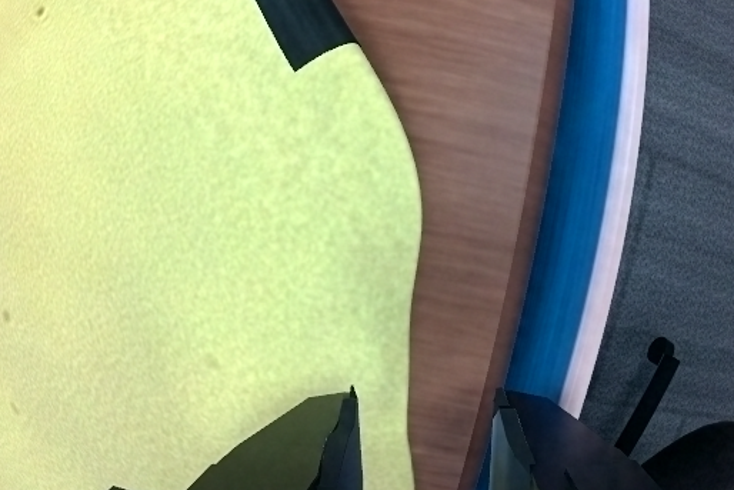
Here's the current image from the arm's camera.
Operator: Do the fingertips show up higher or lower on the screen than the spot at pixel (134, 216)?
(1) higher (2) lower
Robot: (2)
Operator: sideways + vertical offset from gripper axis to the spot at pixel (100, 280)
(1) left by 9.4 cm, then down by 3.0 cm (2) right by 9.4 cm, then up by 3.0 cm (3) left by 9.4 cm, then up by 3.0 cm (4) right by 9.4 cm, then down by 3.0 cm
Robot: (3)
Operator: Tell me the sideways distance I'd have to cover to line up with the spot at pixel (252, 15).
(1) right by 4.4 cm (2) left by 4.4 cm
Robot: (2)
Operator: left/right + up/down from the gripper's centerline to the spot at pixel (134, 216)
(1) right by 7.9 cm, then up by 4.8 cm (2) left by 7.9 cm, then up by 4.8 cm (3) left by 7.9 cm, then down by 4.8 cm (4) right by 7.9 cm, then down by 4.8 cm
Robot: (2)
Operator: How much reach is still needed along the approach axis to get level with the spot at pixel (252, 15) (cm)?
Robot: 0.9 cm
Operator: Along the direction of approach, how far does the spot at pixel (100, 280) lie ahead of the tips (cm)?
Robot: 1.4 cm
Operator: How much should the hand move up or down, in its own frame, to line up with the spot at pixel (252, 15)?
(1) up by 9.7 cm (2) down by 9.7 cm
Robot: (1)
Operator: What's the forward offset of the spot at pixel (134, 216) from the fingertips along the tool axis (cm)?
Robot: 1.4 cm
